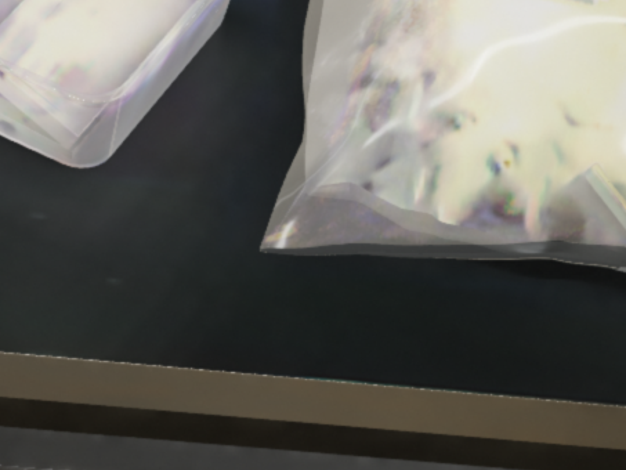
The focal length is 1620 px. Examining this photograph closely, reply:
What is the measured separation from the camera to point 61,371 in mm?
694

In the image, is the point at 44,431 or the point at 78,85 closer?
the point at 78,85

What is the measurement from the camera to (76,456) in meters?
1.31

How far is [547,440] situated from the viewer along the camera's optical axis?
731mm

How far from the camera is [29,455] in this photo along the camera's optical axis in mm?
1306

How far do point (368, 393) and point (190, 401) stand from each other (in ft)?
0.26

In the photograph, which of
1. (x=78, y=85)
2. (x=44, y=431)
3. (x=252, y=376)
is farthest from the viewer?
(x=44, y=431)

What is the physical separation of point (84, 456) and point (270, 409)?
0.63 meters

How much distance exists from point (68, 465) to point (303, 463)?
192 mm

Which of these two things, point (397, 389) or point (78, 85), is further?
point (78, 85)

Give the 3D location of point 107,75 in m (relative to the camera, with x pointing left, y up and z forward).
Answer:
(0.098, 0.076, 0.773)

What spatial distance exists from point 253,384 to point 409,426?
0.08 meters

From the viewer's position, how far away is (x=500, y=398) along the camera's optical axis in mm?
707

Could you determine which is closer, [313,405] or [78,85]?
[313,405]

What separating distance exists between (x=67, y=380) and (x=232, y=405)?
7.3 cm

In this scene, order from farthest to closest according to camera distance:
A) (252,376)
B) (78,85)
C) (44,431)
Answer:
1. (44,431)
2. (78,85)
3. (252,376)

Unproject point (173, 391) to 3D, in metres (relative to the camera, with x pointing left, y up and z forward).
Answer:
(0.061, -0.068, 0.705)

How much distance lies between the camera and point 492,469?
4.461 ft

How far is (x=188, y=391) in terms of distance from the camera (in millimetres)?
705

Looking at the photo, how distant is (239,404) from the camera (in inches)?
28.02

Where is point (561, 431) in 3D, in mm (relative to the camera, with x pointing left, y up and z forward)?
(-111, -88, 726)

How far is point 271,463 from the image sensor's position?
133.3 centimetres

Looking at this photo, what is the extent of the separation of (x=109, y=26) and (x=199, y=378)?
0.19 m
